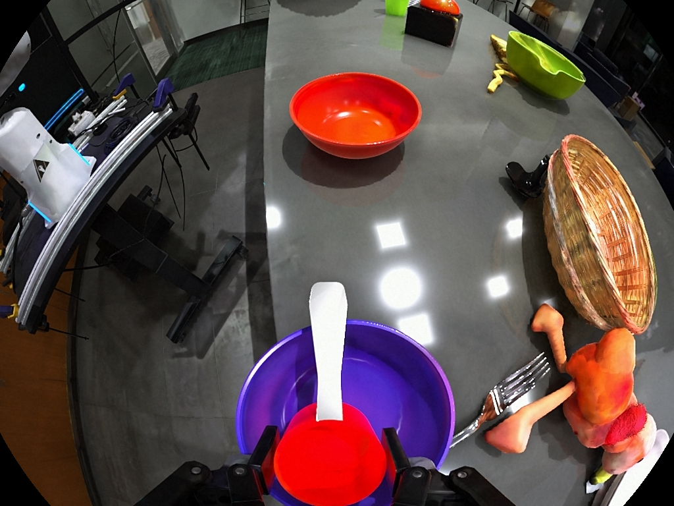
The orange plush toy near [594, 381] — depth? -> 117 mm from the camera.
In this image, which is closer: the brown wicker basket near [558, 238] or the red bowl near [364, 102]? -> The brown wicker basket sits closer.
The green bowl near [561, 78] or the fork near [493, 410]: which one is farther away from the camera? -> The green bowl lies farther out.
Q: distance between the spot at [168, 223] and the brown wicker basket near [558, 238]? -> About 1438 mm.
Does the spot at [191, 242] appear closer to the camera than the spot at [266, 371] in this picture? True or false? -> false
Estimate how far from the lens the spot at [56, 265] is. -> That's 303 mm.
